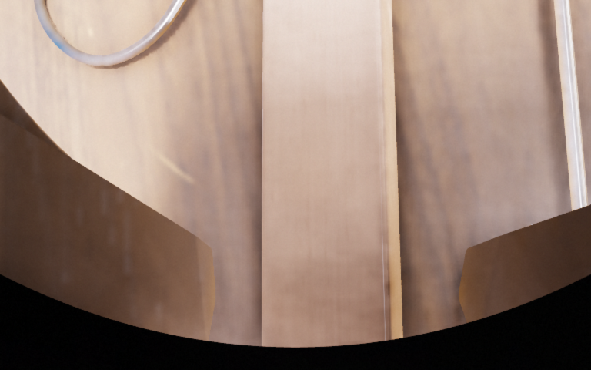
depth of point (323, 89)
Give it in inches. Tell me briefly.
Roughly 5.0 inches from the viewpoint.
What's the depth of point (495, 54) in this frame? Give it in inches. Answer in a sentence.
It's about 5.3 inches away.
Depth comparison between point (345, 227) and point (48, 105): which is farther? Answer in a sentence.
That would be point (48, 105).
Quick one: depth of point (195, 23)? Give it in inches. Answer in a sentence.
Point (195, 23) sits about 6.2 inches away.
